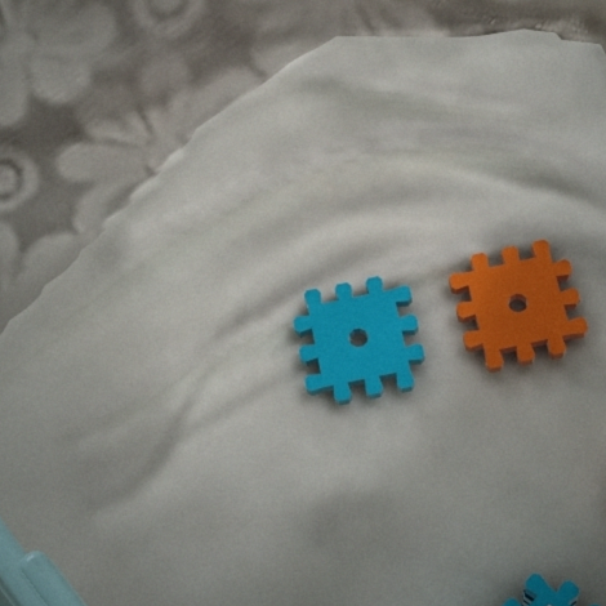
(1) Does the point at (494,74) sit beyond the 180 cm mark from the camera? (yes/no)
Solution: No.
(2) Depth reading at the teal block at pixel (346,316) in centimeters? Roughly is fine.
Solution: 67 cm.
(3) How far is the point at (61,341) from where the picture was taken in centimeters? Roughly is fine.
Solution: 68 cm.
